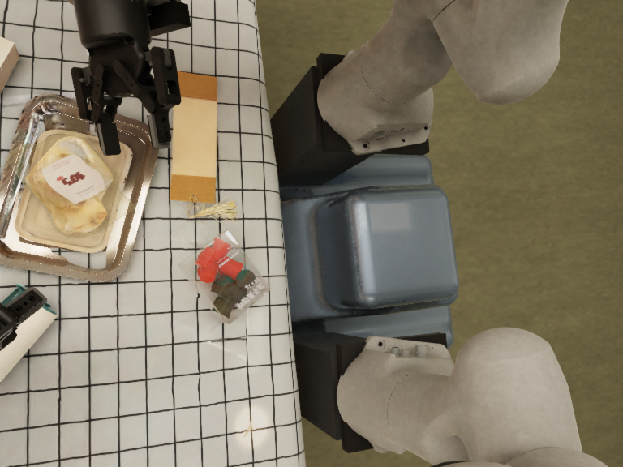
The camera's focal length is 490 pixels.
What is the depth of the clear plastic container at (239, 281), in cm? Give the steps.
Real size ≈ 10.8 cm
Edges: (202, 247), (248, 308)
Size in the image = √((248 − 202)² + (308 − 247)²) = 76 px
Distance = focal length × real size / size in the image = 490 × 10.8 / 76 = 69.6 cm
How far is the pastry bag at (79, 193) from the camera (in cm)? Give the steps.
Real size ≈ 14.3 cm
Edges: (44, 140), (103, 229)
Size in the image = √((103 − 44)² + (229 − 140)²) = 107 px
Distance = focal length × real size / size in the image = 490 × 14.3 / 107 = 65.5 cm
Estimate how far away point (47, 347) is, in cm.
68.2
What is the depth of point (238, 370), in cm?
76.9
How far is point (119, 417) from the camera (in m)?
0.702
